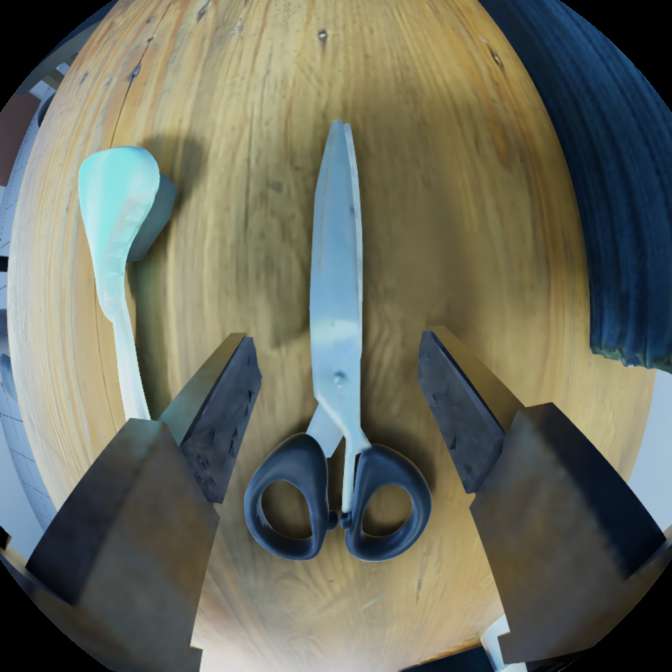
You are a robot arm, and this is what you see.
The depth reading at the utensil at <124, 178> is 0.06 m.
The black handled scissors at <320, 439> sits 0.08 m from the camera.
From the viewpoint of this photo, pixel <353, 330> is 0.08 m away.
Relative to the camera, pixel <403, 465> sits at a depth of 0.08 m.
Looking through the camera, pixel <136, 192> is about 0.06 m away.
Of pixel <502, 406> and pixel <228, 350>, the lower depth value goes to pixel <502, 406>.
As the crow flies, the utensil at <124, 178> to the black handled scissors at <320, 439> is 0.10 m.
